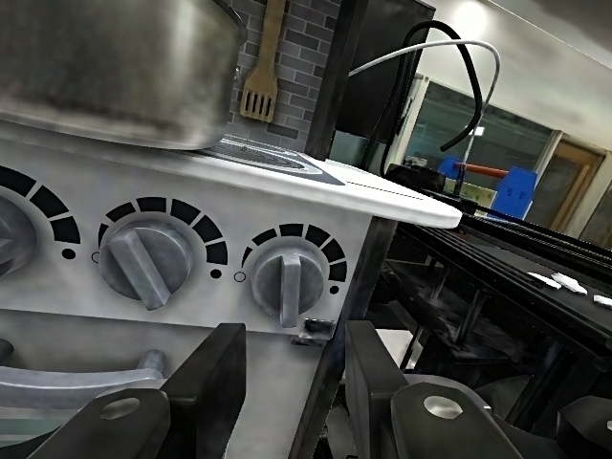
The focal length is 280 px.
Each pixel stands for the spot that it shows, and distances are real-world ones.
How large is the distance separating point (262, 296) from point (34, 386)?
4.49 inches

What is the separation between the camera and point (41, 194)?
0.422 ft

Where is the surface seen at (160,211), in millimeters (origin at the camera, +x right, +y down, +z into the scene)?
(-73, -9, 140)

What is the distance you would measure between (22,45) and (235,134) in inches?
12.65

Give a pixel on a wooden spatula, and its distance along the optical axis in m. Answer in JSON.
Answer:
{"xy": [254, 84], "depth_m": 0.355}

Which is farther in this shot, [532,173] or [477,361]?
[532,173]

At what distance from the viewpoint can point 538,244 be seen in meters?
0.273

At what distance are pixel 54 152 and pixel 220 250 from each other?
84mm

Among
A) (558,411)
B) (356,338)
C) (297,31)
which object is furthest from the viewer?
(297,31)

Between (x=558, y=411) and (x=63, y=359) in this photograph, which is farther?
(x=63, y=359)

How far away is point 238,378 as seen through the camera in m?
0.071

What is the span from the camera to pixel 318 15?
0.353m

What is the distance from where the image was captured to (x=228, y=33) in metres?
0.110

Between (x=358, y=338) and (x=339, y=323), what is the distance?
0.397ft

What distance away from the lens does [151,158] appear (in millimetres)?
118

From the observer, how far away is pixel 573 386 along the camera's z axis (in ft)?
0.550

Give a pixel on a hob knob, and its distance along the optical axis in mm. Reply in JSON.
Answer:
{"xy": [297, 287], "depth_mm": 142}

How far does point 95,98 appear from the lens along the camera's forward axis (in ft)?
0.273

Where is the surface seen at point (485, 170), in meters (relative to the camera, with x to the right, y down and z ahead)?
(0.476, -0.156, 0.744)
